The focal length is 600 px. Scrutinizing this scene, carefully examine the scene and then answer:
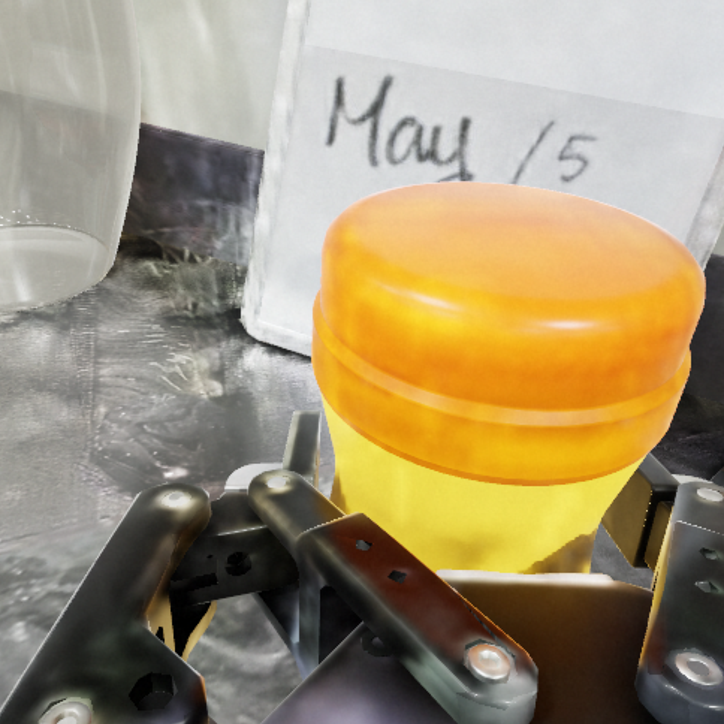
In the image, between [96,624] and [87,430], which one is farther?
[87,430]

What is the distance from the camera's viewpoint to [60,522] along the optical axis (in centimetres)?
30.2

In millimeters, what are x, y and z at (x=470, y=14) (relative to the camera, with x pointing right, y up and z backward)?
(61, 198, -351)

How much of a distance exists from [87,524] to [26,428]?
0.293 feet

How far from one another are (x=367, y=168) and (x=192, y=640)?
333 mm

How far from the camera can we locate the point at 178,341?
440mm

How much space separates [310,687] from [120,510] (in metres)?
0.27

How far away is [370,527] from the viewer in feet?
0.32

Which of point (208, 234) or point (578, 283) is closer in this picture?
point (578, 283)

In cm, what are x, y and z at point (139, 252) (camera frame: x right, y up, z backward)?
(-20.3, 10.0, -54.5)

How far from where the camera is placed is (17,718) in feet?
0.21

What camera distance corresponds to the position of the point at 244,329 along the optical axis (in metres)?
0.46

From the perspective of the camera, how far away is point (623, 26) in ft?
1.08

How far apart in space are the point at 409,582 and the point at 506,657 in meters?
0.02

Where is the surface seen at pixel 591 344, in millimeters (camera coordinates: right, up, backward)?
(34, 2, -89)

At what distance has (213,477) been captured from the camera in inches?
13.30

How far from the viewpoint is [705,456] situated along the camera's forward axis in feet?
1.31

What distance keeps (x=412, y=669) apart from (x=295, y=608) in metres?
0.04

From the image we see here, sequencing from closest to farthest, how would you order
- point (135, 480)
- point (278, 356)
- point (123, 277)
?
point (135, 480), point (278, 356), point (123, 277)

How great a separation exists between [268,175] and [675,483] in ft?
1.13

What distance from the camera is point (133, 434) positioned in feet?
1.18

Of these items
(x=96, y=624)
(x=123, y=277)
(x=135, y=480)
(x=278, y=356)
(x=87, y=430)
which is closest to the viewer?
(x=96, y=624)

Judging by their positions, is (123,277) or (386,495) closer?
(386,495)
